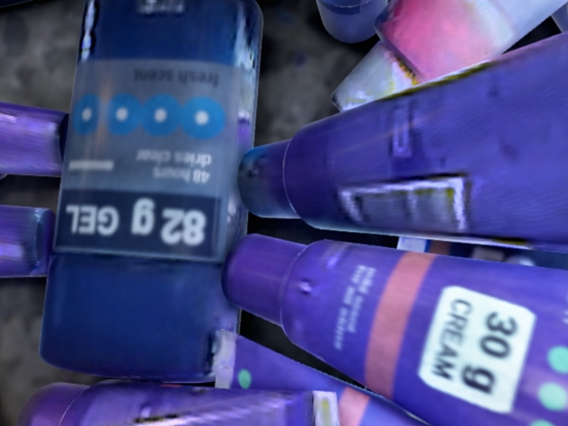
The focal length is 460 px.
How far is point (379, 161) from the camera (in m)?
0.10
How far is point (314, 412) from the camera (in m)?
0.10
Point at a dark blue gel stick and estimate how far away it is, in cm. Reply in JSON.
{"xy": [129, 198], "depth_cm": 13.3}
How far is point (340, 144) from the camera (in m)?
0.11
